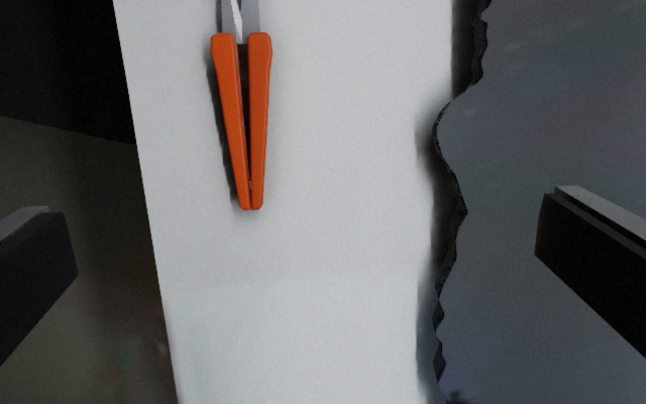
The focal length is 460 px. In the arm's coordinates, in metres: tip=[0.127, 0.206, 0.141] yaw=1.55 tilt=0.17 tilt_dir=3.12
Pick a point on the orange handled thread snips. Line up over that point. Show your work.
Orange handled thread snips: at (225, 58)
Where the gripper would land: (300, 159)
Gap right in the image: about -0.029 m
Gap up in the image: about 0.042 m
Image right, in the arm's axes = (cos(yaw), sin(yaw)) = (cos(1.55), sin(1.55)) = (0.021, 1.000)
Image up, in the arm's axes = (-sin(yaw), cos(yaw)) = (-1.000, 0.021)
Move = gap right * image right + gap up * image up = -0.029 * (0.021, 1.000) + 0.042 * (-1.000, 0.021) = (-0.043, -0.028) m
New position = tip + move = (0.127, 0.206) + (-0.043, -0.028) = (0.084, 0.178) m
Length of the move = sqrt((-0.043)^2 + (-0.028)^2) = 0.051 m
Lined up to begin with (within 0.02 m)? 0.051 >= 0.02, so no
